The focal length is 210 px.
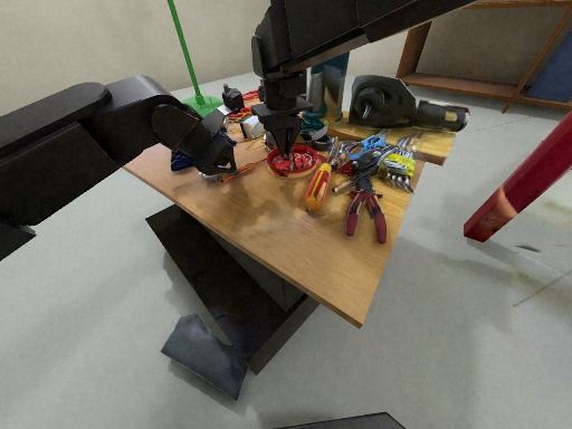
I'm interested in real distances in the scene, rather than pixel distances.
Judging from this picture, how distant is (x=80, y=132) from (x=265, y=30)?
253 millimetres

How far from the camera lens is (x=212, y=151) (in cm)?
33.6

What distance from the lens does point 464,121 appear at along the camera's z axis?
486mm

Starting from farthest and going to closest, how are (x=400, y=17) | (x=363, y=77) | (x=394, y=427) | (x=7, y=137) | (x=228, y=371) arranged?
(x=363, y=77) > (x=228, y=371) > (x=394, y=427) > (x=7, y=137) > (x=400, y=17)

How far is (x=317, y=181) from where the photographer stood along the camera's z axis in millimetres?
373

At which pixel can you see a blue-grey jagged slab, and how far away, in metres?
[203,358], 0.451 metres

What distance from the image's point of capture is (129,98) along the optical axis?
0.237 m

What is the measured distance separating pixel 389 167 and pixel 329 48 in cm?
25.4

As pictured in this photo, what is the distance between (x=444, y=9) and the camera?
0.458ft

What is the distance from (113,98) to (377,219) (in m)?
0.375

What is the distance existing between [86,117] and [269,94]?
24.5 cm

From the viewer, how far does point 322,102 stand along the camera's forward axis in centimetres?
53.8

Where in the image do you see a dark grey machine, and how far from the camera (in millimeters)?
(374, 108), 509 millimeters

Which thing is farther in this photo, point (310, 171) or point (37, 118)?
point (310, 171)

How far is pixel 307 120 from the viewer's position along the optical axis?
1.892ft

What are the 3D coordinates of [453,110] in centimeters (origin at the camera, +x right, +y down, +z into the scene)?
(39.1, -24.4, 49.2)

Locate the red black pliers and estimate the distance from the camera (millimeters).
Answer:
[380, 220], 324 millimeters

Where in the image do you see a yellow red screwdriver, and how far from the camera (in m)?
(312, 202), 0.351 m

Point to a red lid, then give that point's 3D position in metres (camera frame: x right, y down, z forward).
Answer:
[272, 158], at (-0.033, -0.132, 0.491)

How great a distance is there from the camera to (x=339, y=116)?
0.567 meters

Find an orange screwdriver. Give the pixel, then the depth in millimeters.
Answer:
(226, 175), 433 millimeters

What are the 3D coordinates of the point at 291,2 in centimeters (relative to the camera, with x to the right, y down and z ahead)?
(0.5, -22.8, 22.7)
